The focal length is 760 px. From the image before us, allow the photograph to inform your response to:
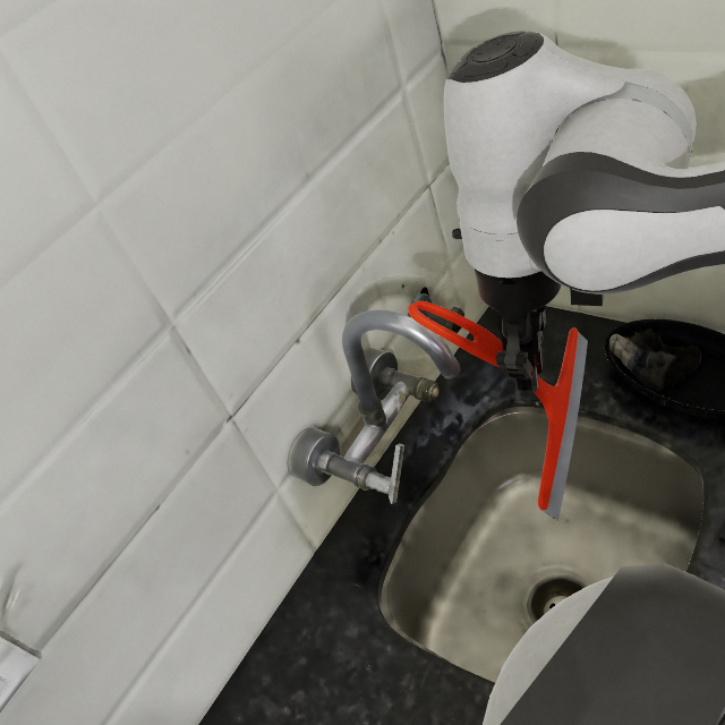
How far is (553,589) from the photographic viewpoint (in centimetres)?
120.2

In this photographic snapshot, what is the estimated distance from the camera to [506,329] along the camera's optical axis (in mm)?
683

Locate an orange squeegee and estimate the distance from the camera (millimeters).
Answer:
(564, 421), 793 millimeters

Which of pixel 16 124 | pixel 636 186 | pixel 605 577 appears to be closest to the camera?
pixel 636 186

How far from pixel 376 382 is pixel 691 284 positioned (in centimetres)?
47.8

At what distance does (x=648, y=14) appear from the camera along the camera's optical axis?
33.77 inches

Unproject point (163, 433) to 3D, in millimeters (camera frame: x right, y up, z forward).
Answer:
(-208, -74, 795)

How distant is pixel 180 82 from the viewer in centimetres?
70.8

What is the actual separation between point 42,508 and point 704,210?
595 millimetres

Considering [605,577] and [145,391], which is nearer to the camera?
[145,391]

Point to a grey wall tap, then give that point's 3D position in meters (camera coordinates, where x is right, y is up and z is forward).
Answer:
(324, 459), at (-0.048, -0.124, 0.971)

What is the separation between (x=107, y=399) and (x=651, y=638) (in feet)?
2.043

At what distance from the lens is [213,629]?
3.072 ft

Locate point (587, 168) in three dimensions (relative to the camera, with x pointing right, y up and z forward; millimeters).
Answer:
(137, 119, 465)

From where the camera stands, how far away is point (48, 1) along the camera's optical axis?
1.940 feet

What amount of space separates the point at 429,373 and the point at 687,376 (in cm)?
38.3

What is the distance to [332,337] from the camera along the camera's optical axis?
993 mm

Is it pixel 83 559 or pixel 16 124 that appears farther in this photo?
pixel 83 559

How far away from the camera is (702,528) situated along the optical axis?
95.4 centimetres

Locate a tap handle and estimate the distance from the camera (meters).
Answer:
(390, 489), 0.925 meters
